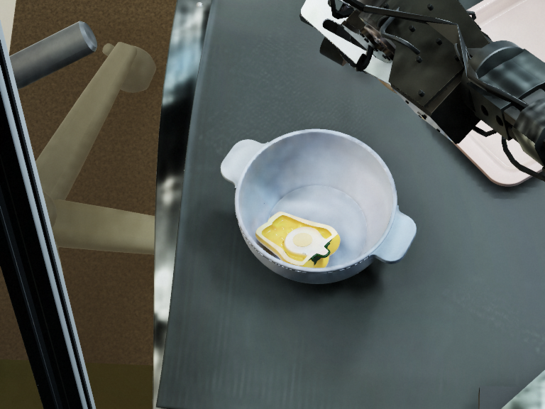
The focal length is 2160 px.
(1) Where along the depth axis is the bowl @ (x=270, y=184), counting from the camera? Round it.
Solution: 1.7 m
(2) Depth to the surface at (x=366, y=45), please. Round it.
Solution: 1.4 m
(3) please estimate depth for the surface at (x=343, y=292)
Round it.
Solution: 1.6 m
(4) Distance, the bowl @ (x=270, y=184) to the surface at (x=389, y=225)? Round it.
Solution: 0.1 m
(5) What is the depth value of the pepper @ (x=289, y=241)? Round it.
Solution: 1.6 m
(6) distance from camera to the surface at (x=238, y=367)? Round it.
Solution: 1.6 m
